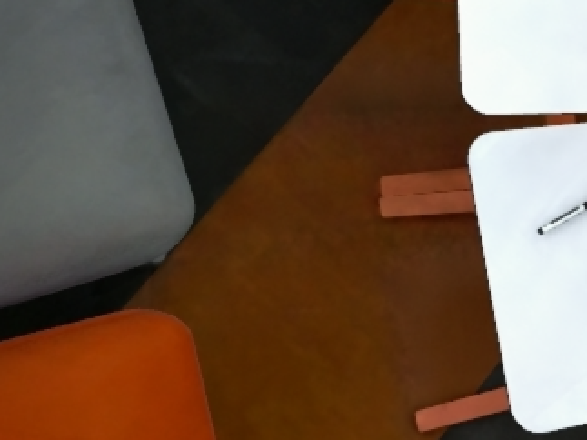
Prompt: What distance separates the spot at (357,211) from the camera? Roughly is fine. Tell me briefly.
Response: 2.2 metres or so.

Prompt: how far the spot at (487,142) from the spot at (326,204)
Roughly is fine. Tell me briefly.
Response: It's about 0.6 metres.

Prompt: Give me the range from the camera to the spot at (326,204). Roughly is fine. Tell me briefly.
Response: The depth is 2.2 metres.

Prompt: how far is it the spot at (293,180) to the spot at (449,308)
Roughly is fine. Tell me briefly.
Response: 0.4 metres or so.

